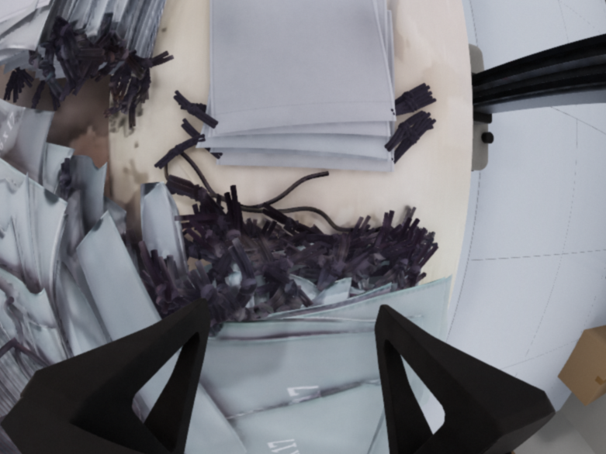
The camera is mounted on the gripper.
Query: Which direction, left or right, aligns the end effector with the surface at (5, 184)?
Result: left
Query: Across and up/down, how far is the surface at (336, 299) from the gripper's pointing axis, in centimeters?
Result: right: 2.8 centimeters, then down: 4.5 centimeters
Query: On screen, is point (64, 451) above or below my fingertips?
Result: below
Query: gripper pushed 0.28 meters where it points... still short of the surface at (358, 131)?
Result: no
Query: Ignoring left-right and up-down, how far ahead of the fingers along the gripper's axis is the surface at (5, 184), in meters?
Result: 0.017 meters
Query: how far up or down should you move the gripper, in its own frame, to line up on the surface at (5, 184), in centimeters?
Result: up: 6.0 centimeters
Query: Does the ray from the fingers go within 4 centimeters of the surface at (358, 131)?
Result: no
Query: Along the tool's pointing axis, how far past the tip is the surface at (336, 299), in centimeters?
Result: 6.5 centimeters
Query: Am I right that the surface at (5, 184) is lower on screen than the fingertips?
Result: no
